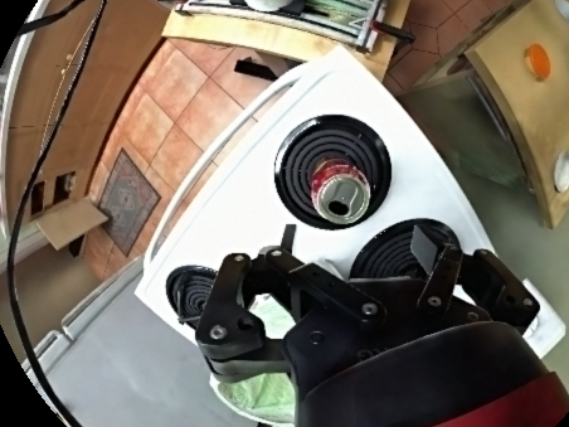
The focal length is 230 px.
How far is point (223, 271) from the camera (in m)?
0.094
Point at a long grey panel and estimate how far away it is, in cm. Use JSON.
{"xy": [126, 280], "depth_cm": 64.3}
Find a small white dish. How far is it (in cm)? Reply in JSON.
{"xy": [567, 165], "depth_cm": 32.9}
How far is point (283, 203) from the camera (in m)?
0.381
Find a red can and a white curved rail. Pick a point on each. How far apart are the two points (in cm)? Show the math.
Red can: pixel (339, 174), depth ≈ 23.6 cm
White curved rail: pixel (271, 92), depth ≈ 39.0 cm
Offset in the image plane ≈ 19.5 cm
Depth offset = 39.0 - 23.6 = 15.4 cm
Distance = sqrt(offset in the image plane^2 + depth offset^2) = sqrt(19.5^2 + 15.4^2) = 24.8 cm
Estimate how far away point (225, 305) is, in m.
0.074
